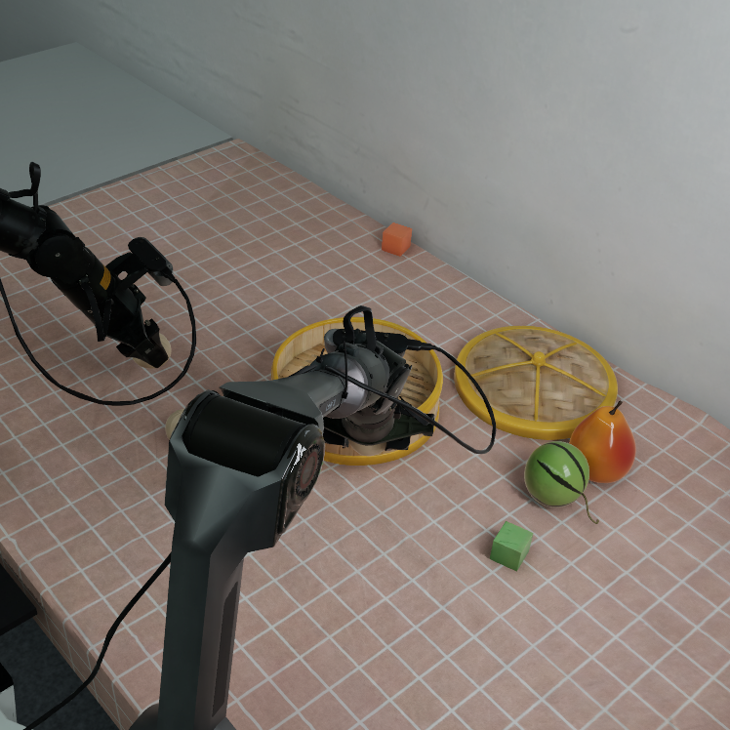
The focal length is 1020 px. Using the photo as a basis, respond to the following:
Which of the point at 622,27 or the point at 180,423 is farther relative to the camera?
the point at 622,27

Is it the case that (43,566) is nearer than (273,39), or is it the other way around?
(43,566)

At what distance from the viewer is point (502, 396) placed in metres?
1.34

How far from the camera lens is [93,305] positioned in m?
1.15

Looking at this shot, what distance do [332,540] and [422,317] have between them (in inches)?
17.63

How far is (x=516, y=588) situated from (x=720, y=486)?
318 millimetres

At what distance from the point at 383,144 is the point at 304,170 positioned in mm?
235

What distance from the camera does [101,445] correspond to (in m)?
1.27

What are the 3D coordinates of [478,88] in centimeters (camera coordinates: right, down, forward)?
(15.9, -38.7, 142.8)

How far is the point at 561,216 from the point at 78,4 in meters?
1.31

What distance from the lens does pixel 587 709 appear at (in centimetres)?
101.2

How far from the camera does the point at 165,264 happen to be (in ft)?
4.03

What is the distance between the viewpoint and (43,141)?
1.89 metres

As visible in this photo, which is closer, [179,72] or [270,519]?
[270,519]

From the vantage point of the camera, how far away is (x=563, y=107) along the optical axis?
4.368 ft

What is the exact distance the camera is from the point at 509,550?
1130mm

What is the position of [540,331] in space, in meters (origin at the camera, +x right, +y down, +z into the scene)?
(0.250, -0.048, 1.458)
